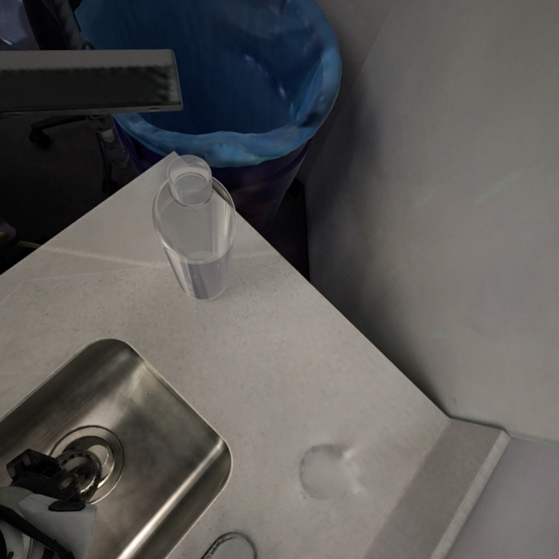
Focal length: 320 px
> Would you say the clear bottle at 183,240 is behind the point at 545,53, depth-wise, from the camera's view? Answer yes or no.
no
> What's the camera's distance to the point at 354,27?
roughly 80.2 centimeters
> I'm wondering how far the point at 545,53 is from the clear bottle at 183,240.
roughly 46.7 centimeters
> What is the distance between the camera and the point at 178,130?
roughly 106.5 centimeters
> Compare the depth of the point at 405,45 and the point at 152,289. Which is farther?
the point at 405,45
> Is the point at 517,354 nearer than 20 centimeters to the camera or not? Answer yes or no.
no
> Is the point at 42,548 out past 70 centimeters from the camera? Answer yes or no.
no
